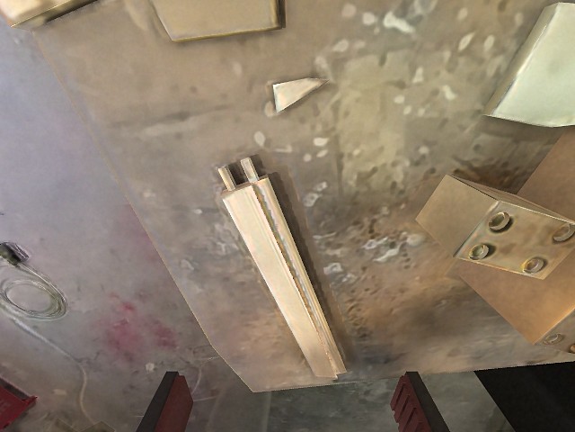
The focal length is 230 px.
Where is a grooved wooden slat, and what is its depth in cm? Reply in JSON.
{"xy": [260, 212], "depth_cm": 18.9}
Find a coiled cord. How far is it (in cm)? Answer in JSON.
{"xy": [14, 255], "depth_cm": 106.8}
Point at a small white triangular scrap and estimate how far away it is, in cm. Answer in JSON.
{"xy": [290, 89], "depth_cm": 16.0}
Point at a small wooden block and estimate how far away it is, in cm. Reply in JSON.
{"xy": [457, 207], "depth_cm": 17.4}
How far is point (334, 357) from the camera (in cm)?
29.2
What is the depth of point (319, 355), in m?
0.279
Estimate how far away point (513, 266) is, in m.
0.169
